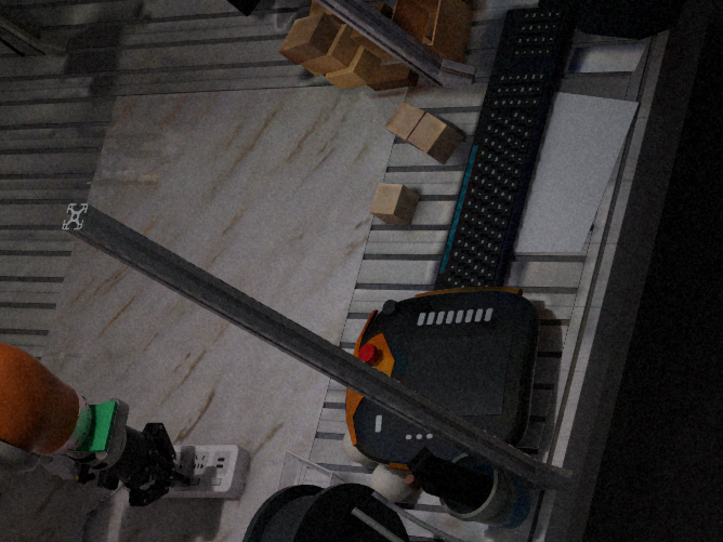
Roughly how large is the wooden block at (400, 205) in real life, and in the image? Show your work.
Physical size ~ 6.1 cm
Edge pixels: (374, 197), (415, 211)
Size in the image = sqrt((415 - 374)**2 + (211 - 197)**2) = 43 px
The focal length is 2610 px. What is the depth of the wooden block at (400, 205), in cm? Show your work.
Depth = focal length * physical size / size in the image = 2610 * 6.1 / 43 = 370.3 cm
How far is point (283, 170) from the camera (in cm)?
391.0
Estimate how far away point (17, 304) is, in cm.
422.1
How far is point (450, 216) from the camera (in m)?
3.66
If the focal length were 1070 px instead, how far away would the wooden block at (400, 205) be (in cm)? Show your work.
Depth = focal length * physical size / size in the image = 1070 * 6.1 / 43 = 151.8 cm
